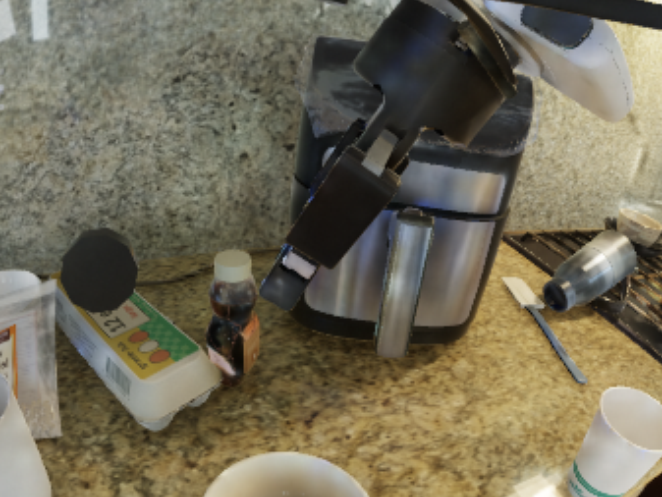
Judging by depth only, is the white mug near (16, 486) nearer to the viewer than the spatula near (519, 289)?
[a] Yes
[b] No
a

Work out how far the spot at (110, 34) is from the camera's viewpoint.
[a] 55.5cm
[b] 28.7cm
a

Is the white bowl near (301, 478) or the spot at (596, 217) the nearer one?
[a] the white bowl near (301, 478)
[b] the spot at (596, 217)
a

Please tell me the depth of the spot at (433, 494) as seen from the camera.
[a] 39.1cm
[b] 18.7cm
a

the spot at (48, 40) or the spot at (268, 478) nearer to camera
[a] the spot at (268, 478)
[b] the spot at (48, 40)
a

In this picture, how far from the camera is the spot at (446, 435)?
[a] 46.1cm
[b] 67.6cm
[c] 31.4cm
a

